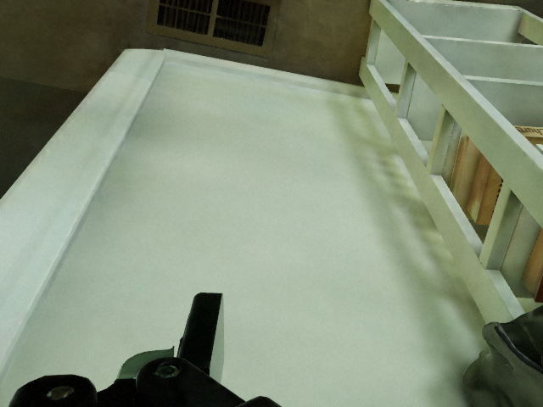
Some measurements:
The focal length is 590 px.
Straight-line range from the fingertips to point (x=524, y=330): 383 millimeters.
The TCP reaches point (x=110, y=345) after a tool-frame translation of 164 millimeters left, 166 millimeters down and 302 millimeters forward.
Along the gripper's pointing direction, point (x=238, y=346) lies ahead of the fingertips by 329 millimeters.
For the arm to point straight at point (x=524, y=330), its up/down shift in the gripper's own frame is 152 millimeters down.
